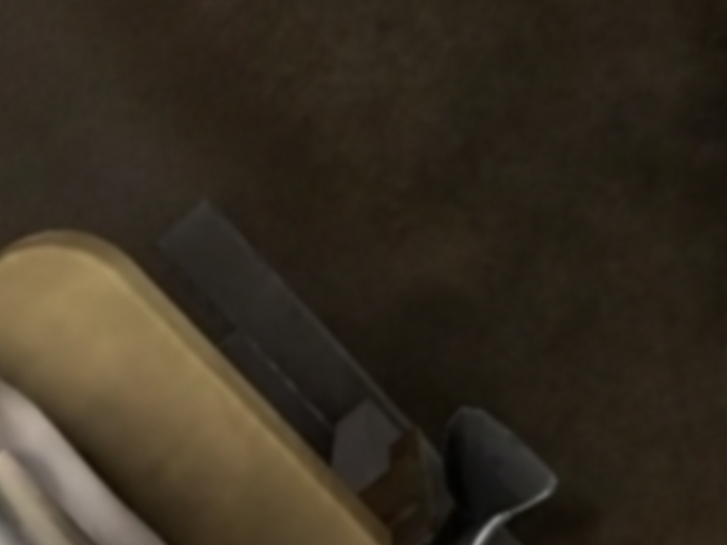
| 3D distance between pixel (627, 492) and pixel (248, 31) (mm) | 733 |
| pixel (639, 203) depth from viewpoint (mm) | 1038 |
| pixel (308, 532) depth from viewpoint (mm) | 327 |
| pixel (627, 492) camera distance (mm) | 1118 |
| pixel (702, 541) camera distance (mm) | 1132 |
